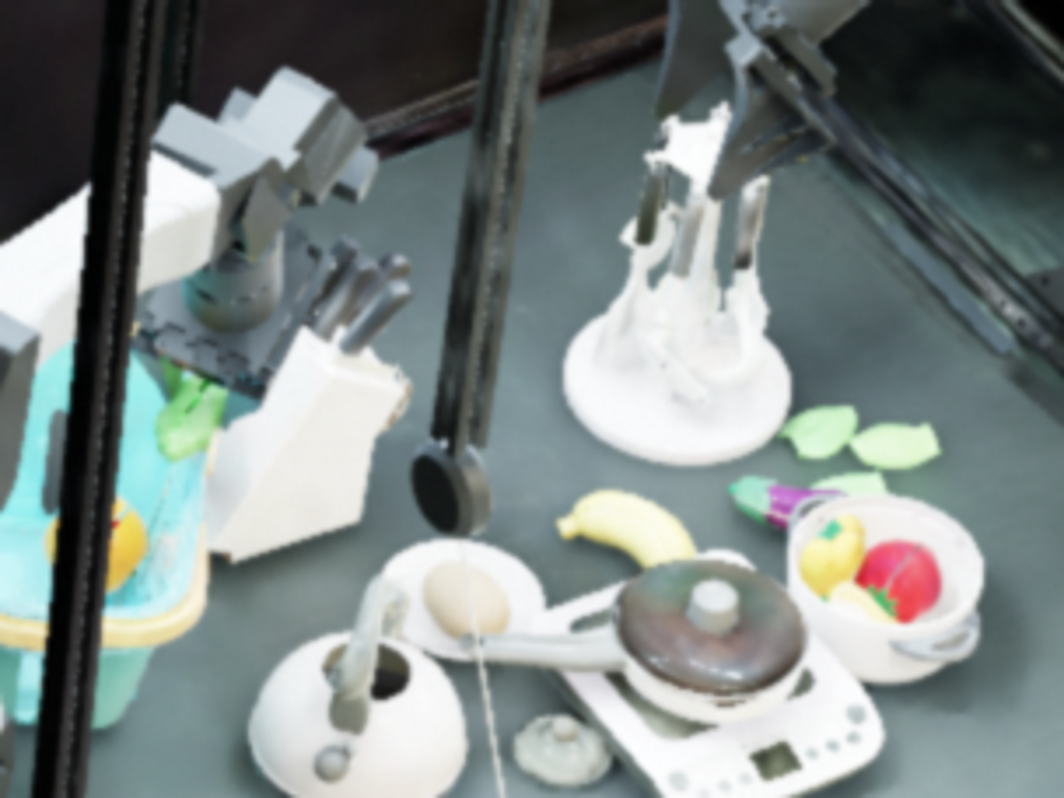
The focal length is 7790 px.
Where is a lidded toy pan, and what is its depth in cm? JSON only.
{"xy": [715, 652], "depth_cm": 452.0}
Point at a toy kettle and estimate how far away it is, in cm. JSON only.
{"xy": [358, 715], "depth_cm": 446.0}
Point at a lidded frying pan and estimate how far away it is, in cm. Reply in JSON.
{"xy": [593, 659], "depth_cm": 453.1}
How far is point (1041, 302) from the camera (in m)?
4.857
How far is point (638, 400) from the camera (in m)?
4.768
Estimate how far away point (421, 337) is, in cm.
481.7
